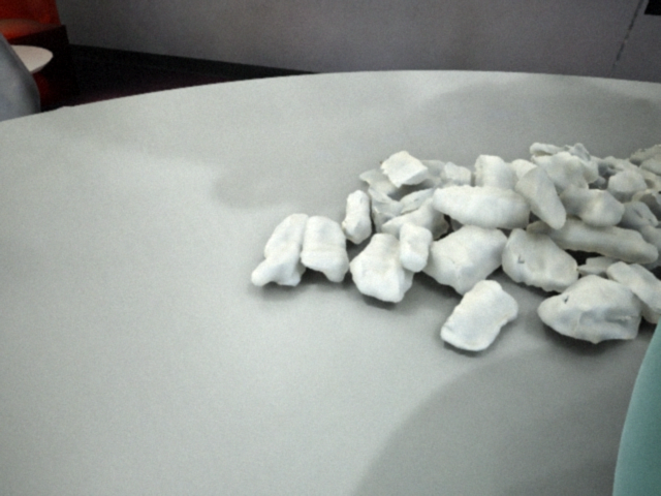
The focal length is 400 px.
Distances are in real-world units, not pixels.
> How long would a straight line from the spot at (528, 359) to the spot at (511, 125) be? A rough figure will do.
About 19 cm
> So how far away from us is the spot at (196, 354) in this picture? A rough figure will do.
About 13 cm
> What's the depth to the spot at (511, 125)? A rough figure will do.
About 26 cm
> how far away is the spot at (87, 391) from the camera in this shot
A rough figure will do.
About 12 cm
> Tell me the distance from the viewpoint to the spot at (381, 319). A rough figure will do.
About 14 cm
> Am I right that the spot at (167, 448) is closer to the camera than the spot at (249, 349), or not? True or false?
True
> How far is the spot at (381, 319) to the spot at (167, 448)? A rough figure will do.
About 7 cm
